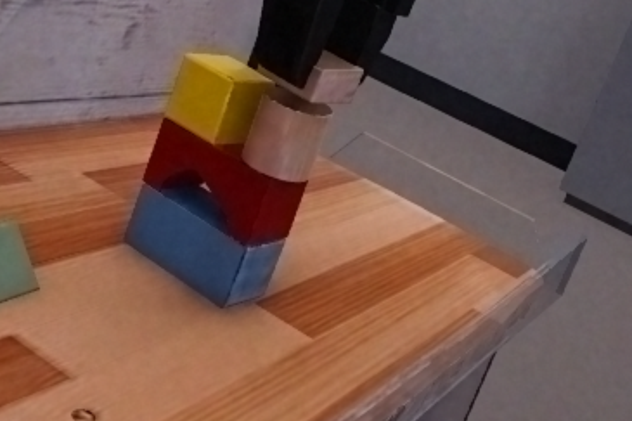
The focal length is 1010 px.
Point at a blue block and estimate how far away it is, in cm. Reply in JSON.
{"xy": [217, 262], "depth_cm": 41.2}
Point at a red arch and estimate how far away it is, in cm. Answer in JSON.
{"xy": [260, 207], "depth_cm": 40.2}
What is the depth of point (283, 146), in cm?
40.0
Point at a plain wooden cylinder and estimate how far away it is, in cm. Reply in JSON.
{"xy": [272, 153], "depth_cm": 40.0}
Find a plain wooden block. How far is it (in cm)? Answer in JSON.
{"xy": [341, 82], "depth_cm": 40.3}
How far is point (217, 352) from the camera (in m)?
0.379
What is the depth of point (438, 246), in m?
0.582
